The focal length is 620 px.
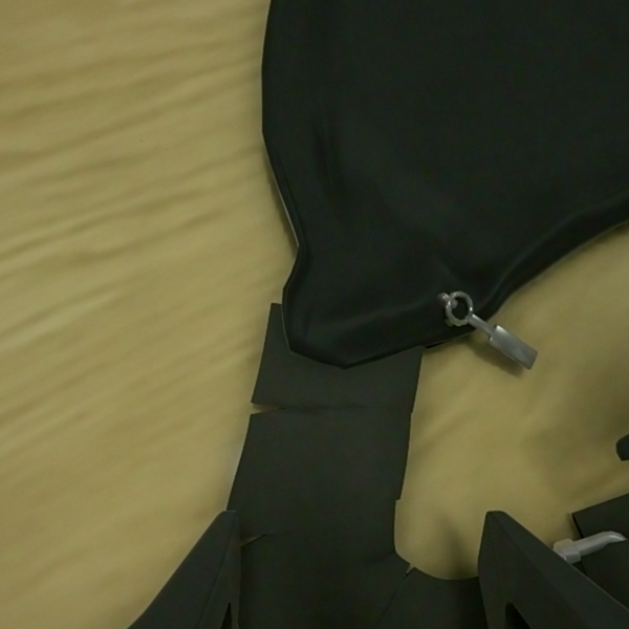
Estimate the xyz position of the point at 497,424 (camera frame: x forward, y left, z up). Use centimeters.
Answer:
(15.0, -4.4, -2.7)

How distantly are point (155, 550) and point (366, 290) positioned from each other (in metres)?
0.077

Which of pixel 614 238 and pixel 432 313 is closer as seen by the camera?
pixel 432 313

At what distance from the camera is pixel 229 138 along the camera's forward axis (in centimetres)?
17.6

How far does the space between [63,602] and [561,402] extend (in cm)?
12.5

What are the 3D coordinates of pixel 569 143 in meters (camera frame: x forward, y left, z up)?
(0.167, -0.068, 0.046)

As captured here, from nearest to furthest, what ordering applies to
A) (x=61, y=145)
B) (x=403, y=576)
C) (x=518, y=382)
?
(x=403, y=576) < (x=518, y=382) < (x=61, y=145)

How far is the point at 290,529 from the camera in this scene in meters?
0.135

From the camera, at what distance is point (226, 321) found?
157 millimetres

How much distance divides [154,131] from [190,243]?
38mm

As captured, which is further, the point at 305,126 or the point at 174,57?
the point at 174,57

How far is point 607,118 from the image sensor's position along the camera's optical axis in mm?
168

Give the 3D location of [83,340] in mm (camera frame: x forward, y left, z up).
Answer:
(155, 59, -7)

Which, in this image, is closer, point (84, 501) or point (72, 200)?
point (84, 501)

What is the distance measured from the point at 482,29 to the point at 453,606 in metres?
0.153

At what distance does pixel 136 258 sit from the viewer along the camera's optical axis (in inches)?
6.41

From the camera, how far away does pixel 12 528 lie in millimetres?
139

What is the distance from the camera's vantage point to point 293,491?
13.7 centimetres

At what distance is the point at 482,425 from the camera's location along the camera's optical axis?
0.150 meters

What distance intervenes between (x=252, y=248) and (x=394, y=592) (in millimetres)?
91

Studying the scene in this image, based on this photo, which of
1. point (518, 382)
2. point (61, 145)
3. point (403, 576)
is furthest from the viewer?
point (61, 145)

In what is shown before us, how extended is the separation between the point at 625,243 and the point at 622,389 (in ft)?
0.133

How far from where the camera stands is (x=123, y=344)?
0.507 feet
